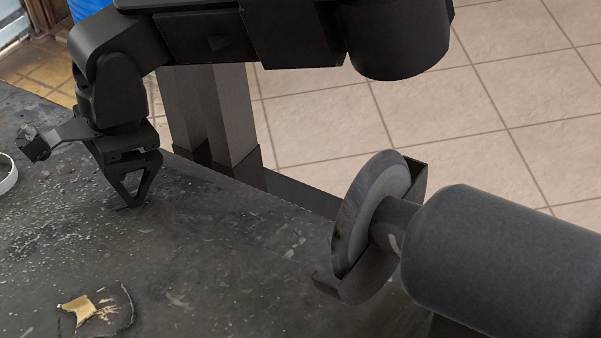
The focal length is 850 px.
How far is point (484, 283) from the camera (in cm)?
66.5
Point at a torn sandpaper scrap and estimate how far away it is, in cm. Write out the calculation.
Location: (117, 306)
Opposite edges: (77, 323), (131, 302)
Size in the image = sqrt((131 - 77)^2 + (323 - 302)^2) = 58 px
Actual size ≈ 6.0 cm
Depth = focal length * actual size / size in the image = 850 * 6.0 / 58 = 87.9 cm
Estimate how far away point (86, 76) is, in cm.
84.8
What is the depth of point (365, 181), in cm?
71.4
